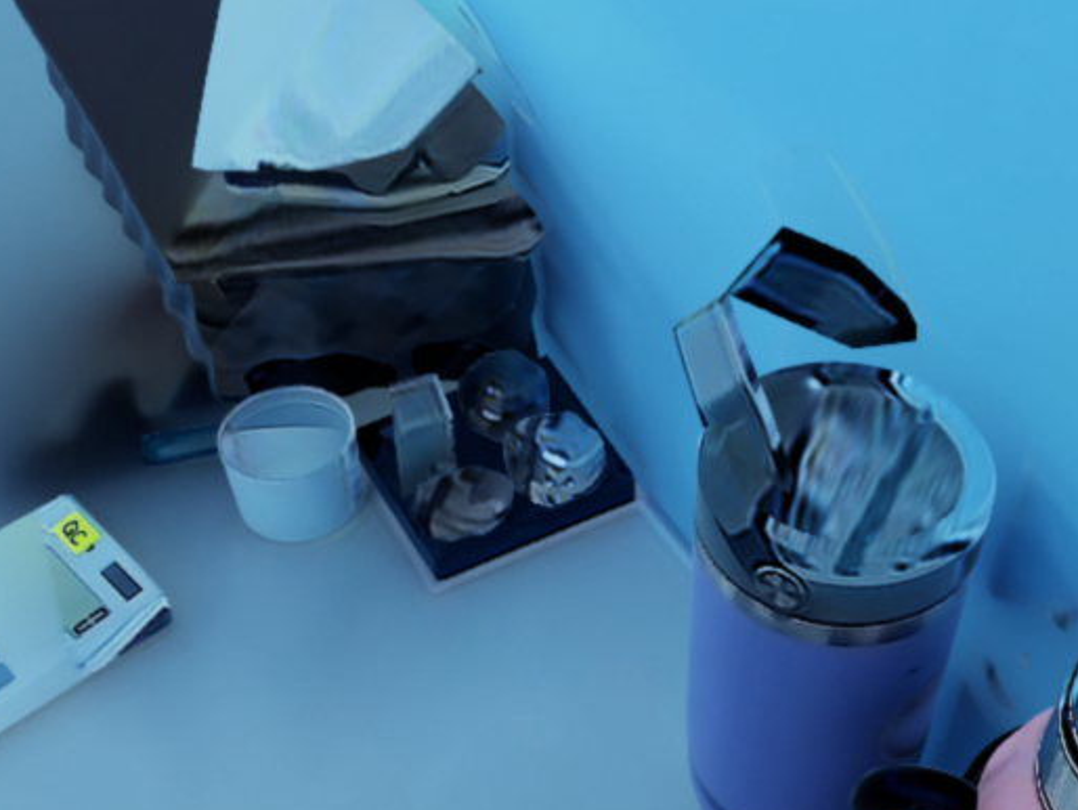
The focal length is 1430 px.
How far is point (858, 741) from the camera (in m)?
0.459
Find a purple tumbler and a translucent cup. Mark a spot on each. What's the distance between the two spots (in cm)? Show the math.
Purple tumbler: pixel (814, 695), depth ~ 44.0 cm
Translucent cup: pixel (277, 496), depth ~ 68.5 cm
Difference across the image ~ 24.1 cm
Depth difference = 68.5 - 44.0 = 24.5 cm
Straight-line distance = sqrt(difference across the image**2 + depth difference**2) = sqrt(24.1**2 + 24.5**2) = 34.4 cm
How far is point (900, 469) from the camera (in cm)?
42.9
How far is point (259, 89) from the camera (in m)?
0.692
